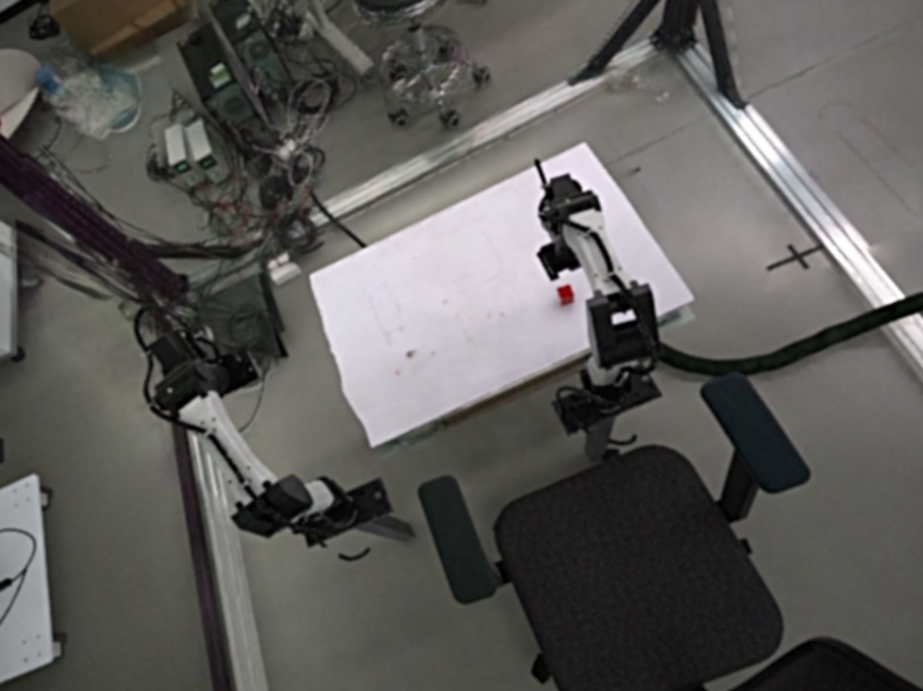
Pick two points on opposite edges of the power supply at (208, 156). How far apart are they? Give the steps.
True size ≈ 26.9 cm
Opposite edges: (192, 123), (221, 180)
Apparent size = √((221 - 192)² + (180 - 123)²) = 64 px
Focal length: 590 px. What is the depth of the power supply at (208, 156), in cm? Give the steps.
Distance from the camera = focal length · true size / apparent size = 590 · 26.9 / 64 = 248.0 cm
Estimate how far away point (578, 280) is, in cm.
137.8
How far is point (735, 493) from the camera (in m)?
1.209
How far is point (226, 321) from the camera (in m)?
2.327
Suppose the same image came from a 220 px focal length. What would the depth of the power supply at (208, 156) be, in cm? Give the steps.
Distance from the camera = focal length · true size / apparent size = 220 · 26.9 / 64 = 92.5 cm
